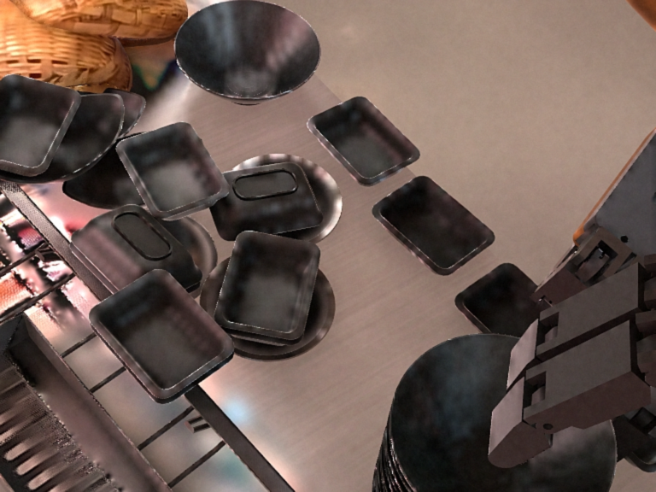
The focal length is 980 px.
In this image, the black bowl seen at (274, 46) is behind the metal dish rack seen at (263, 469) by roughly 28.1 cm.
The difference in camera distance, pixel (95, 6) minus pixel (587, 223), is 23.5 cm.
Pixel (279, 13) lies at roughly 94.9 cm from the camera.
Measured point to point, the metal dish rack seen at (263, 469) and the black bowl seen at (274, 46) are 44.7 cm apart.
The picture puts pixel (494, 411) at a depth of 41.9 cm.
From the lens, pixel (96, 456) is about 69.3 cm away.
